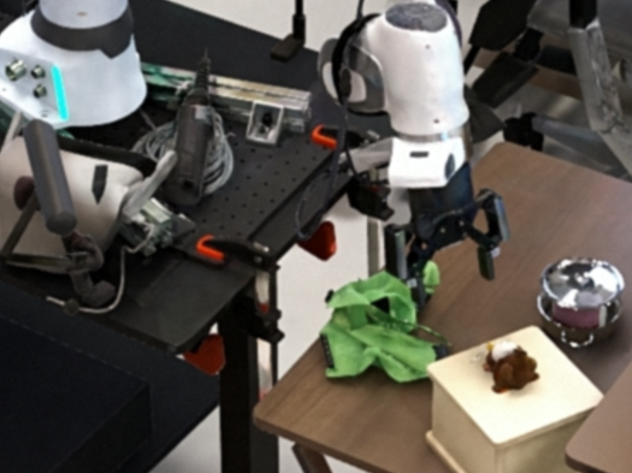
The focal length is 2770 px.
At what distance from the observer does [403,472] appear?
124.69 inches

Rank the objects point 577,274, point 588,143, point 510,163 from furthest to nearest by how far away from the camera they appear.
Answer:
point 588,143
point 510,163
point 577,274

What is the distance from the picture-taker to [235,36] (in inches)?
147.17

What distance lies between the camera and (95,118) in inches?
137.07

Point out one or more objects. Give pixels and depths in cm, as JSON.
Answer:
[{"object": "silver pot lid", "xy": [578, 281], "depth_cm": 332.2}, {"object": "green towel", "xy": [346, 350], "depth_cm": 333.0}]

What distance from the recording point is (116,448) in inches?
155.15

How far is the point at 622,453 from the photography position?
118.29 inches

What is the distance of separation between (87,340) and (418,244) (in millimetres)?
1140

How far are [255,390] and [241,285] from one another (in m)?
0.34

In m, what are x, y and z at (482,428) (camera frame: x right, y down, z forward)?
(0.183, 0.211, 3.060)

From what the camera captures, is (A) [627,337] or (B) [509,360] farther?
(A) [627,337]

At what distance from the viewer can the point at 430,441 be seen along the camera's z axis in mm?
3195

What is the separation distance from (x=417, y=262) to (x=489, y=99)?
1.32 m

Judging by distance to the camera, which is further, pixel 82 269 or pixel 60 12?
pixel 60 12

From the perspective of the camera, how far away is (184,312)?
3290 millimetres

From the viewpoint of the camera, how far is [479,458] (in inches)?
122.21

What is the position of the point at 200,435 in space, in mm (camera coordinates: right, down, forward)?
(-178, 306, 4264)

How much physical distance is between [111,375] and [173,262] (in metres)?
0.64
